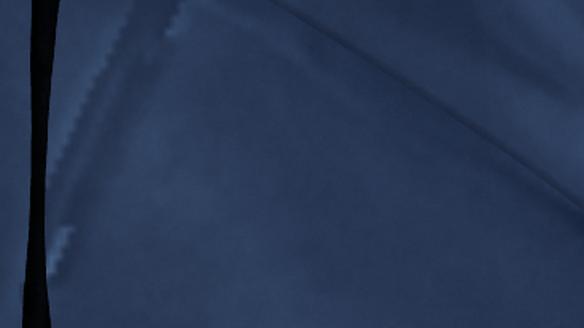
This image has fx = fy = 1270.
<question>What is the distance between the surface at (105, 179) and the surface at (10, 96), measured point to point? Reply in plain English.</question>
<answer>The distance is about 2.6 cm.</answer>
<question>What is the distance between the surface at (474, 101) and the surface at (244, 137), measured point to point? Reply in plain English.</question>
<answer>The distance is about 4.4 cm.</answer>
<question>What is the distance between the surface at (540, 191) and the surface at (514, 195), measured point to point? Reply in plain English.</question>
<answer>The distance is about 0.5 cm.</answer>
<question>quick q: the surface at (474, 101) under 50 cm from the cam? Answer yes or no.</question>
<answer>yes</answer>
<question>depth of the surface at (10, 96)
Reply in plain English.</question>
<answer>About 25.3 cm.</answer>
<question>From the camera, how far is the surface at (105, 179)? Reply in plain English.</question>
<answer>24.9 cm or so.</answer>
<question>So is the surface at (514, 195) further from the camera than 10 cm, would you say? Answer yes or no.</question>
<answer>yes</answer>
<question>What is the depth value of the surface at (540, 191)? Reply in plain English.</question>
<answer>The surface at (540, 191) sits about 24.6 cm away.</answer>
